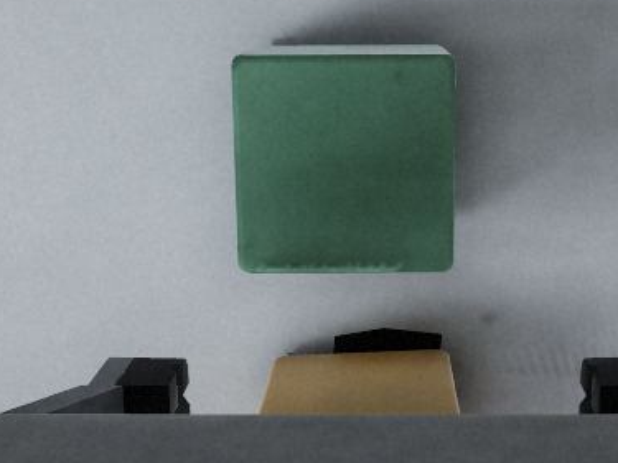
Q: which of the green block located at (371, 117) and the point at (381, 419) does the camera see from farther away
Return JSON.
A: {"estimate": "green block located at (371, 117)"}
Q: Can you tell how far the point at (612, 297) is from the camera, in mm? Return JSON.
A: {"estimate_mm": 270}
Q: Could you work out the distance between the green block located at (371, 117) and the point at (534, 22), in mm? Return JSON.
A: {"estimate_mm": 66}
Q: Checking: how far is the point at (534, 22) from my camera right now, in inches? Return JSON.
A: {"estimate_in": 10.0}
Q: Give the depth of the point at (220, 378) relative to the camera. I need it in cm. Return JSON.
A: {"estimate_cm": 28.2}
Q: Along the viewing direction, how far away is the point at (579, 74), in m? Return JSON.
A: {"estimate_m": 0.257}
